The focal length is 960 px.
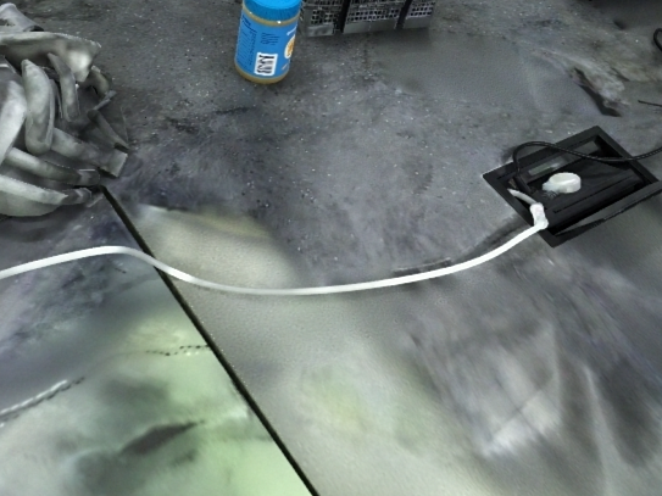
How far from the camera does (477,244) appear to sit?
1.15 m

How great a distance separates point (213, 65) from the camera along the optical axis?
1.27 m

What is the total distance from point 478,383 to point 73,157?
51.8 cm

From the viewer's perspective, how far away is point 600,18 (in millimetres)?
1526

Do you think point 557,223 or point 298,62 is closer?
point 557,223

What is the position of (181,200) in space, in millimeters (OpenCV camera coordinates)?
(-174, -55, 1110)

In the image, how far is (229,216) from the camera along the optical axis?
110.8 cm

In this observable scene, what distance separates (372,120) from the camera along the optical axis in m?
1.26

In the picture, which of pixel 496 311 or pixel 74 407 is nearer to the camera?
pixel 74 407

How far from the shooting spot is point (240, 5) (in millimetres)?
1371

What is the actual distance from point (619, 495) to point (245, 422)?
382 millimetres

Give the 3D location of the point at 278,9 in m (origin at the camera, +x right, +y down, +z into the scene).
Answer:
(-0.065, -0.296, 1.174)

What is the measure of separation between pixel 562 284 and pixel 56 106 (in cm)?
62.3

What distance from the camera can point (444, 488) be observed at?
3.069ft

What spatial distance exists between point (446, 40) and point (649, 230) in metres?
0.41

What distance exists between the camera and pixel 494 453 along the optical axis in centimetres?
97.0

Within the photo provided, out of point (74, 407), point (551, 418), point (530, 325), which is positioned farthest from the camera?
point (530, 325)
